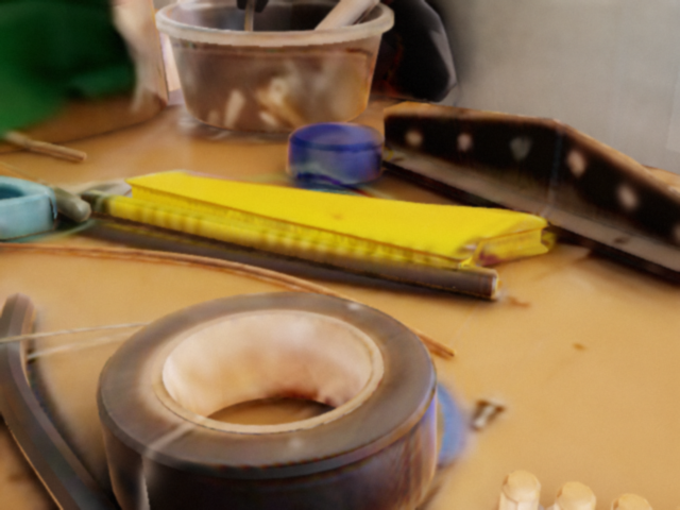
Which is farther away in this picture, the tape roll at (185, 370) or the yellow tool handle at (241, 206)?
the yellow tool handle
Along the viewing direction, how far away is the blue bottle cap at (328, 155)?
12.2 inches
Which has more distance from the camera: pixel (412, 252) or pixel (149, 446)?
pixel (412, 252)
